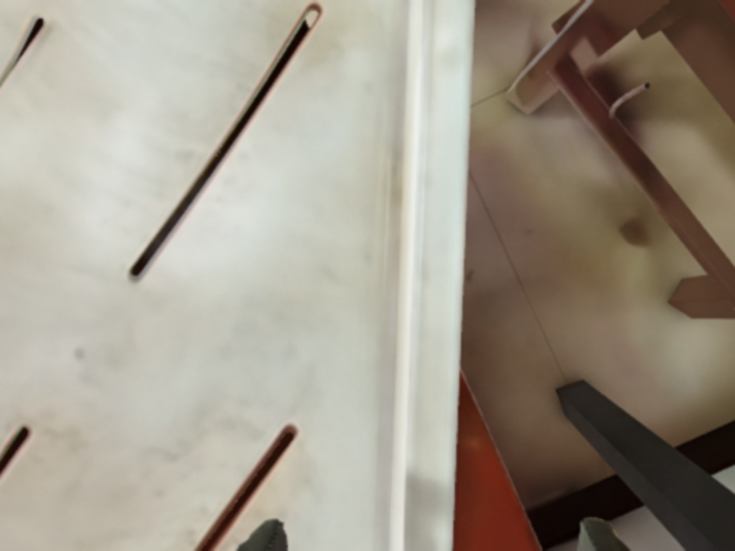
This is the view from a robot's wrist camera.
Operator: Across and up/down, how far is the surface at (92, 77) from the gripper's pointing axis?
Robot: It's 130 mm to the left and 93 mm up.
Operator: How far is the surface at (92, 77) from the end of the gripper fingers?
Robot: 197 mm.
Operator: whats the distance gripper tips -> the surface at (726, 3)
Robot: I'd put it at 393 mm.
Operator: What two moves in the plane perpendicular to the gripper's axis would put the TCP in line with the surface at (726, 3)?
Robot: To center the surface at (726, 3) on the tool axis, the gripper moves 208 mm to the right and 148 mm up.
